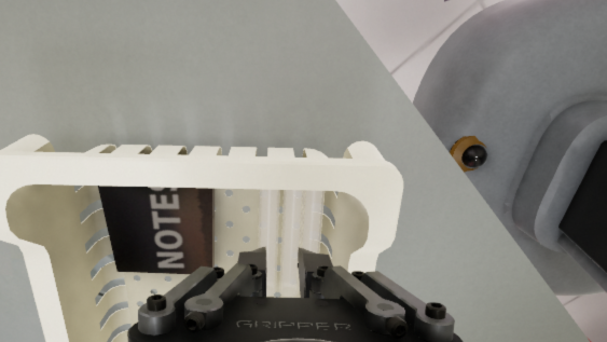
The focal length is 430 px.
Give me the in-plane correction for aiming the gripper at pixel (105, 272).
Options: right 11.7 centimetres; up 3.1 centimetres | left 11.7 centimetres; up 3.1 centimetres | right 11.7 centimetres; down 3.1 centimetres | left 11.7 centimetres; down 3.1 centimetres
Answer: left 11.7 centimetres; down 3.1 centimetres
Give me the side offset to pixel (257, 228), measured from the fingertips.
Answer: Left 1.4 centimetres.
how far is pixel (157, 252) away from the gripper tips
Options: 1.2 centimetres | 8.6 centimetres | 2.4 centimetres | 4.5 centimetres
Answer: 8.6 centimetres
